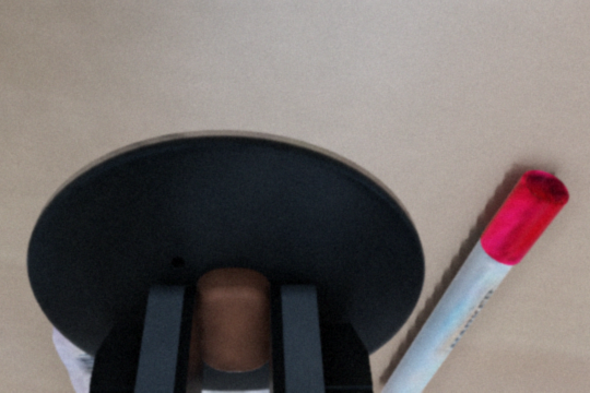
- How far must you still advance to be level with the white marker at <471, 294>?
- Approximately 111 mm
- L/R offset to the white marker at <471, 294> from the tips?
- 83 mm right
